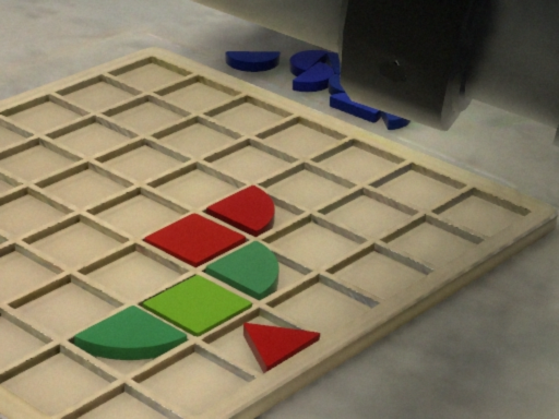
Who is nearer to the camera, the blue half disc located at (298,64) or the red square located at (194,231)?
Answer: the red square
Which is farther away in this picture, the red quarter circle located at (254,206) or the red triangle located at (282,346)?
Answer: the red quarter circle
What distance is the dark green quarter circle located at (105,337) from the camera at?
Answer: around 45.7 cm
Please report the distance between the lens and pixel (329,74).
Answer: around 64.8 cm
